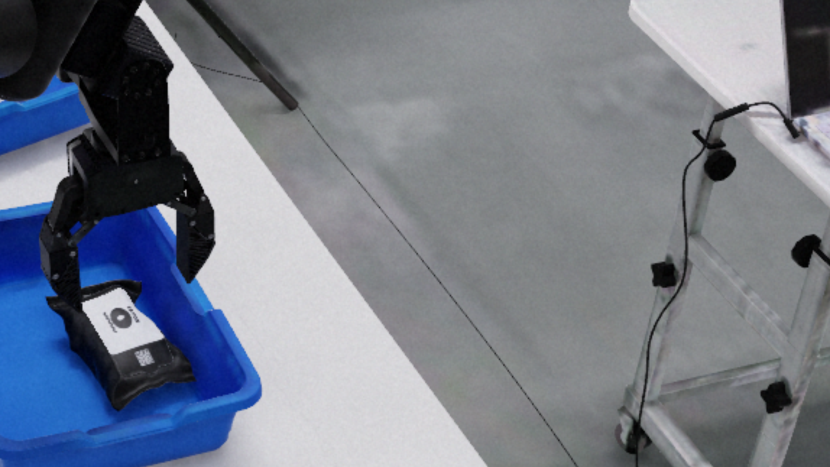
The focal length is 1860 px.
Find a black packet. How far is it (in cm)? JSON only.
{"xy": [120, 354], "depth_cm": 161.6}
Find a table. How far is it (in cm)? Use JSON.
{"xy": [817, 291], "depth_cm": 222.9}
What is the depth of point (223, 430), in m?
1.552
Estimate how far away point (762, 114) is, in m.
2.159
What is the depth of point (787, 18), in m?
2.119
